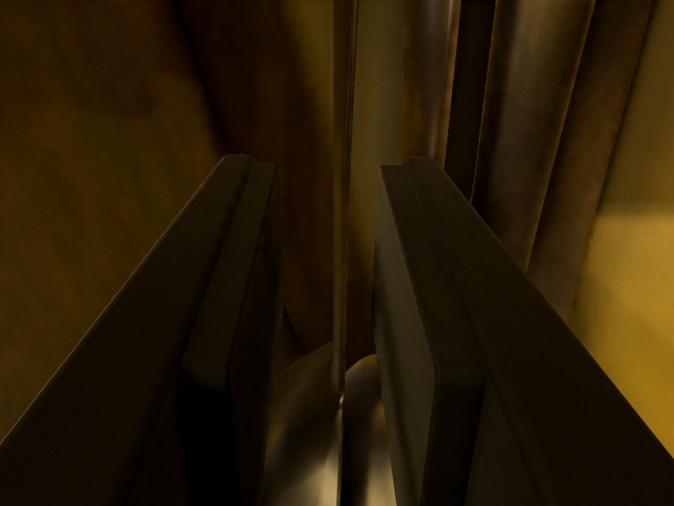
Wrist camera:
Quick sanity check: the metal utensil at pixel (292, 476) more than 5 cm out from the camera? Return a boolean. true
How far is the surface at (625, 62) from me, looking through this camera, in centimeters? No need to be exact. approx. 7 cm
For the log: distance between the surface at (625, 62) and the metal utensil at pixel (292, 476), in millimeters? approx. 79 mm
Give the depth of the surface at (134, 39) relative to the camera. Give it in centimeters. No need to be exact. approx. 12 cm
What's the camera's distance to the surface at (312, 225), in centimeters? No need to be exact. approx. 13 cm
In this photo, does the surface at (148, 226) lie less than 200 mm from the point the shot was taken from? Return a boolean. true
